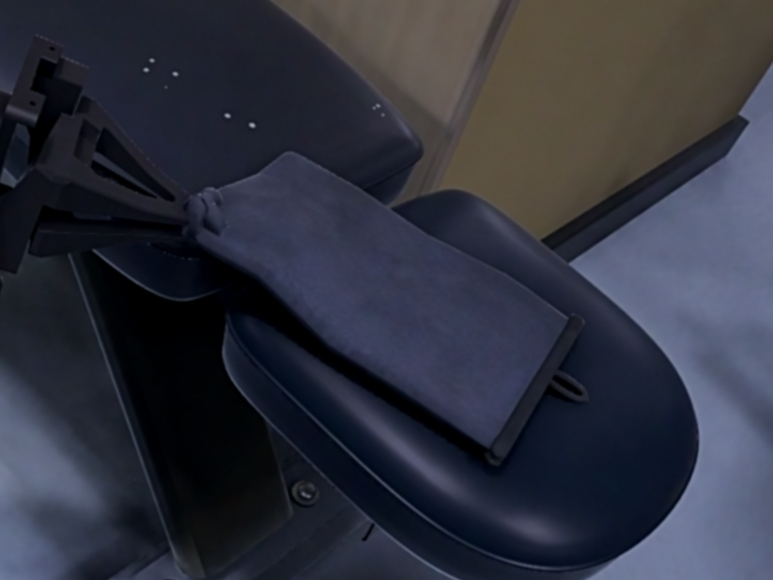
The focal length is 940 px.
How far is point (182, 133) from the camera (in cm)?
57.3
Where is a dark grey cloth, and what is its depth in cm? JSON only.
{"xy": [440, 307], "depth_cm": 49.8}
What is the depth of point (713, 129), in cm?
155.8
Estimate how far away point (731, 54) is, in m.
1.318
